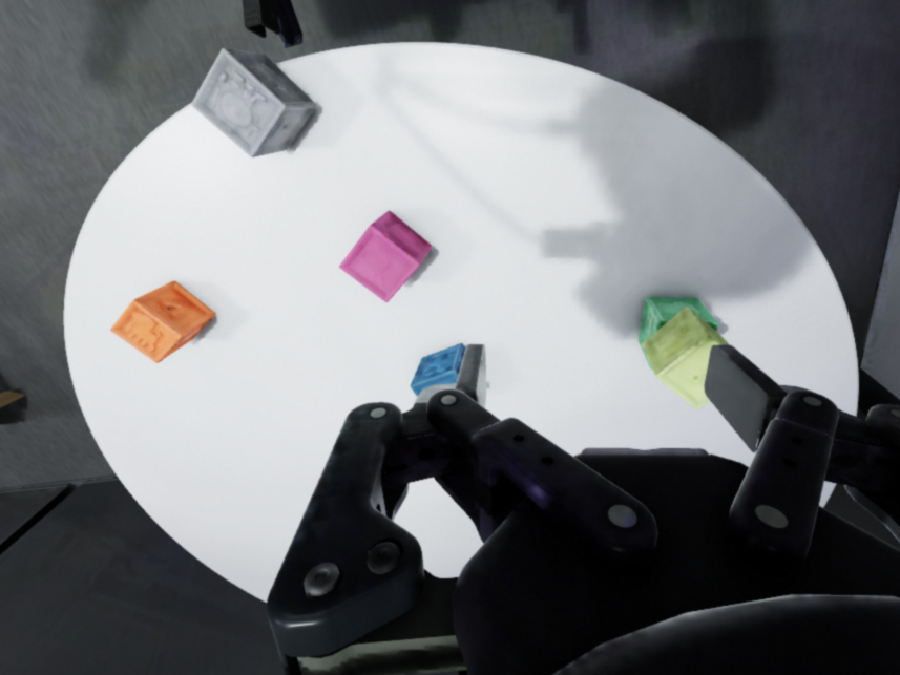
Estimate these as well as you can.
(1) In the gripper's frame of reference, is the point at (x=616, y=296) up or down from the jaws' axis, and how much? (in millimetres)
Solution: 60 mm down
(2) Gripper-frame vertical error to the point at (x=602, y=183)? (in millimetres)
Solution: 53 mm up
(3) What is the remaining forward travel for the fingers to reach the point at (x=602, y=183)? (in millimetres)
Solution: ~240 mm
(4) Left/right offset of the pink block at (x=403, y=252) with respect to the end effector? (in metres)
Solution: 0.127 m to the left
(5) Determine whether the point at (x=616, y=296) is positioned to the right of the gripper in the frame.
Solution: Yes
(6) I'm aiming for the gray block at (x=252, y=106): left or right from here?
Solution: Left
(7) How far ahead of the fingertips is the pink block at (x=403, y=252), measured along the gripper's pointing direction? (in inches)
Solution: ~7.9 in
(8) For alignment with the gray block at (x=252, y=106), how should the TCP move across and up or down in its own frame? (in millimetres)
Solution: 233 mm to the left / 112 mm up
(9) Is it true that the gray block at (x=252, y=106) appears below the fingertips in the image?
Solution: No
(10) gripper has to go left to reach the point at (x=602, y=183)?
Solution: No
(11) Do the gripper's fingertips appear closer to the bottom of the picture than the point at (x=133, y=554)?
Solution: No
